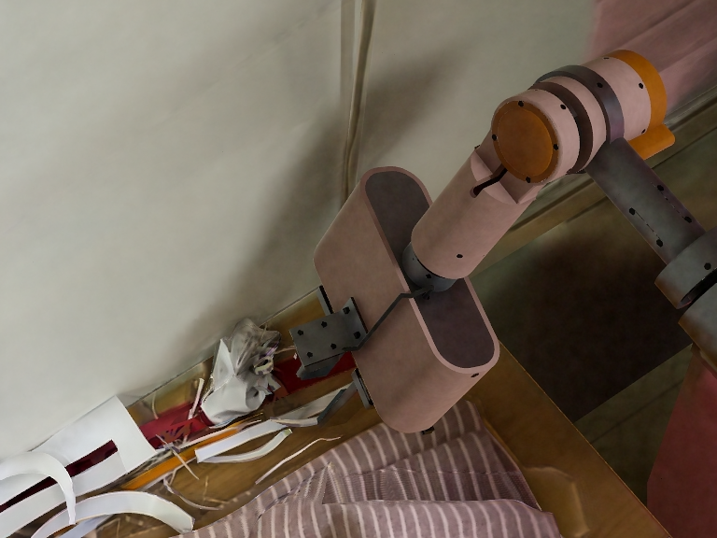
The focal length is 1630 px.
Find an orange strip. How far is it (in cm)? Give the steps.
Pixel: (130, 485)
Opposite edges: (121, 491), (179, 460)
Apparent span = √((179 − 121)² + (491 − 460)²) = 66 px
Physical span ≈ 4.4 cm
Depth = focal length × physical span / apparent span = 1630 × 4.4 / 66 = 108.7 cm
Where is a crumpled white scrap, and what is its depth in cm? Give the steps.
Pixel: (255, 364)
Opposite edges: (233, 420), (258, 327)
Apparent span = √((258 − 233)² + (420 − 327)²) = 96 px
Physical span ≈ 6.9 cm
Depth = focal length × physical span / apparent span = 1630 × 6.9 / 96 = 117.2 cm
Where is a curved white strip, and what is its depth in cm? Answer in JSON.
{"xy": [110, 500], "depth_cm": 109.4}
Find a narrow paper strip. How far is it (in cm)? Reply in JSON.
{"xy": [217, 449], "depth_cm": 111.7}
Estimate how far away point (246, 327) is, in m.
1.149
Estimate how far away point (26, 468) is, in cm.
109.0
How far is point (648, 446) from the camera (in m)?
1.943
